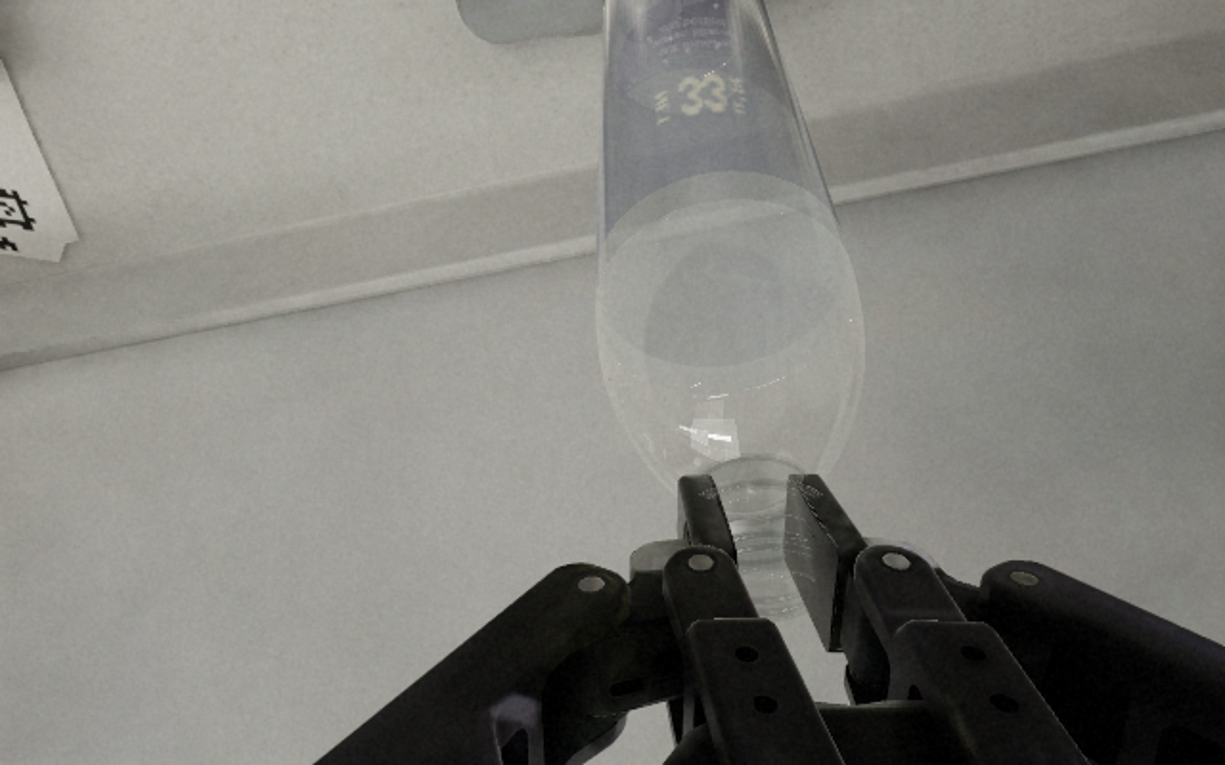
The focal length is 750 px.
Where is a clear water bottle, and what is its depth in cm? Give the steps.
Position in the image: (682, 186)
Endpoints: (595, 311), (860, 311)
Span in the image = 860 - 595 = 265 px
Real span ≈ 6.5 cm
Depth = focal length × real span / span in the image = 750 × 6.5 / 265 = 18.4 cm
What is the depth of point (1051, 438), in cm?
36.2
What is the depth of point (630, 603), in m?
0.122
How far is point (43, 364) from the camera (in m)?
0.617
